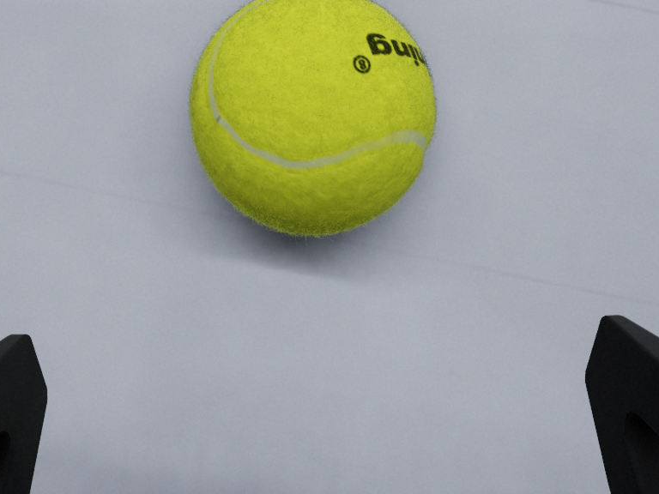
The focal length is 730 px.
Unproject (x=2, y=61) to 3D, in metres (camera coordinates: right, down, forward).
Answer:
(-0.104, -0.059, 0.232)

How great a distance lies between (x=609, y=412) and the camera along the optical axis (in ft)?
0.360

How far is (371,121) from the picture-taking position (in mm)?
172

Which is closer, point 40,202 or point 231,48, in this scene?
point 231,48

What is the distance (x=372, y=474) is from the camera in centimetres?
23.4

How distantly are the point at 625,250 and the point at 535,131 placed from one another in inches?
1.88

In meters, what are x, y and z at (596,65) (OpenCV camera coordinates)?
(0.086, -0.058, 0.236)

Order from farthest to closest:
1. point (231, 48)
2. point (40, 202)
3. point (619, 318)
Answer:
1. point (40, 202)
2. point (231, 48)
3. point (619, 318)

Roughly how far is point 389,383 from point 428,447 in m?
0.024

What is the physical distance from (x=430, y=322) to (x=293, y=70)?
0.332ft

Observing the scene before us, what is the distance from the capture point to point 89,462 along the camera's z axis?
23.2cm

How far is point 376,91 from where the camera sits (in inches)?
6.76

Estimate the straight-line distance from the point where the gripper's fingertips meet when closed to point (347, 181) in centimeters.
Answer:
6.9

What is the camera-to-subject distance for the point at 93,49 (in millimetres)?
233

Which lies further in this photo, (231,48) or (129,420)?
(129,420)

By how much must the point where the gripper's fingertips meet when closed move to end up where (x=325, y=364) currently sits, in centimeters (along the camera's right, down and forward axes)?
(0.1, 2.0, 11.7)

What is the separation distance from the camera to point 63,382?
232 mm

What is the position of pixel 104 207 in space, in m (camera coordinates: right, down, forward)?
(-0.072, -0.013, 0.233)

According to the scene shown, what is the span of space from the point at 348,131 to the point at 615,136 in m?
0.109

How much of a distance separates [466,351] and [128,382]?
10.8 cm

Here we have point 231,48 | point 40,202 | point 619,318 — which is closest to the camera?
point 619,318

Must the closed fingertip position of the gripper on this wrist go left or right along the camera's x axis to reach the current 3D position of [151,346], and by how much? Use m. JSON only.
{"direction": "left", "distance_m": 0.054}

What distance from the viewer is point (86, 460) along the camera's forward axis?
23.2 centimetres

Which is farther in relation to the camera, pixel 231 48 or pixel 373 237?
pixel 373 237

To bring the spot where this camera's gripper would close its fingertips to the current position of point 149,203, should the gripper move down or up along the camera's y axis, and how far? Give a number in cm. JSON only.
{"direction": "up", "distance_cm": 3.1}

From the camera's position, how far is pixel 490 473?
23.5 centimetres
